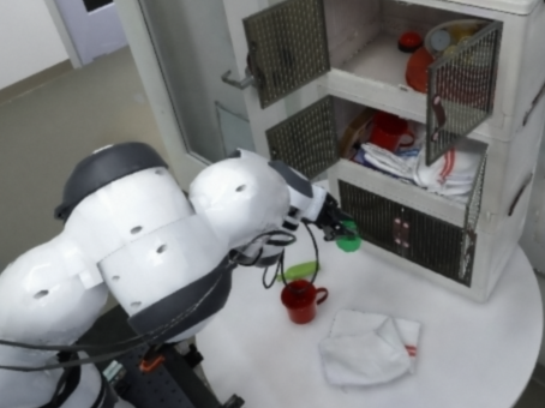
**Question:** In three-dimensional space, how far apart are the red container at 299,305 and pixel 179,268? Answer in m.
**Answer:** 0.95 metres

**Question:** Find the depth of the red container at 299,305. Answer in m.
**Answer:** 1.47 metres

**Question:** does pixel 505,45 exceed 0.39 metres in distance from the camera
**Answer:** yep

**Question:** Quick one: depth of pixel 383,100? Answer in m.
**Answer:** 1.15 metres

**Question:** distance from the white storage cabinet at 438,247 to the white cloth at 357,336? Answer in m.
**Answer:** 0.30 metres

